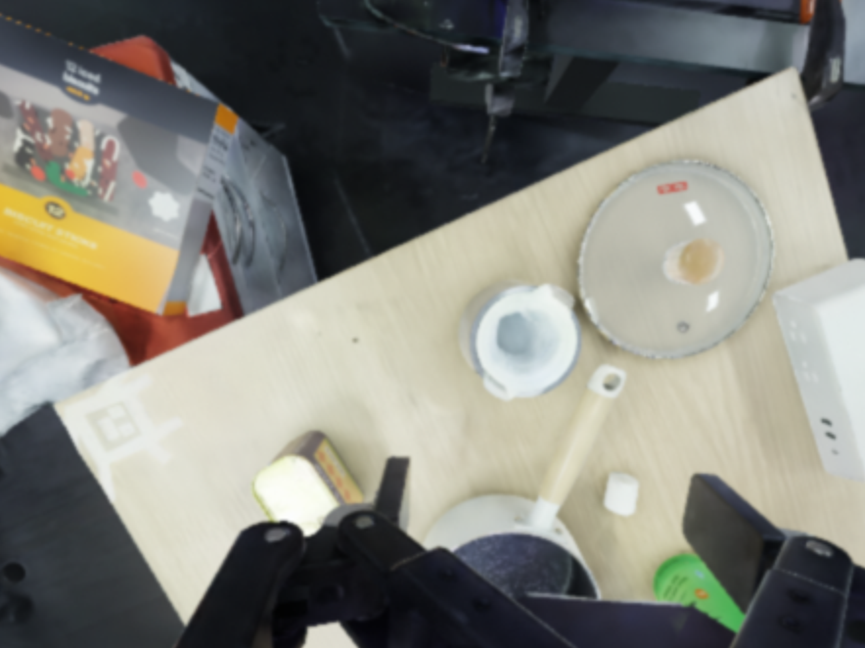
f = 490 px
The glass lid at (691,228) width?
about 0.171 m
Does the white container at (531,325) stretch wider than 0.04 m? Write 1 for yes and 0 for no.
1
Which is the more faraway one, the flat cardboard box at (87,179) or the white container at (531,325)?
the flat cardboard box
I want to know how far the glass lid at (691,228) is from the camera.
about 0.411 m
Between the flat cardboard box at (87,179) and the glass lid at (691,228), how far is it?
about 0.642 m
